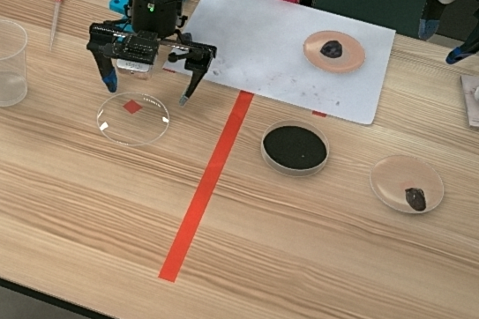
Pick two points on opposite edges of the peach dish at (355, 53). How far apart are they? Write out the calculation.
Physical size ≈ 9.2 cm
Opposite edges: (302, 51), (364, 51)
Apparent size = 364 - 302 = 62 px
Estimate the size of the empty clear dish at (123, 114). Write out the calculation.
Physical size ≈ 9.6 cm
Opposite edges: (97, 119), (169, 119)
Apparent size = 169 - 97 = 72 px
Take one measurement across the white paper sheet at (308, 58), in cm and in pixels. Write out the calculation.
Physical size ≈ 29.8 cm
Opposite edges: (186, 25), (383, 78)
Apparent size = √((383 - 186)² + (78 - 25)²) = 204 px
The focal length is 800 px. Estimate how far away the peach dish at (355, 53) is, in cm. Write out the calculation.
Distance from the camera = focal length · physical size / apparent size = 800 · 9.2 / 62 = 118.7 cm
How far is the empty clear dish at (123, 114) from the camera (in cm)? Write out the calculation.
Distance from the camera = focal length · physical size / apparent size = 800 · 9.6 / 72 = 106.7 cm
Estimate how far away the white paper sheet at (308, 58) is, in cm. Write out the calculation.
Distance from the camera = focal length · physical size / apparent size = 800 · 29.8 / 204 = 116.9 cm
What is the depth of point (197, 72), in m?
1.001
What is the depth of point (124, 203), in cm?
97.6
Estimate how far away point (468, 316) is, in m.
0.896
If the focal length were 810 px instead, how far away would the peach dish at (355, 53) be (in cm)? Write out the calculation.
Distance from the camera = focal length · physical size / apparent size = 810 · 9.2 / 62 = 120.2 cm
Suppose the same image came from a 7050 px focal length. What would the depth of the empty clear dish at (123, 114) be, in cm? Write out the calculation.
Distance from the camera = focal length · physical size / apparent size = 7050 · 9.6 / 72 = 940.0 cm
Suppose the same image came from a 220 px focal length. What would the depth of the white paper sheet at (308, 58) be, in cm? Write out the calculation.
Distance from the camera = focal length · physical size / apparent size = 220 · 29.8 / 204 = 32.1 cm
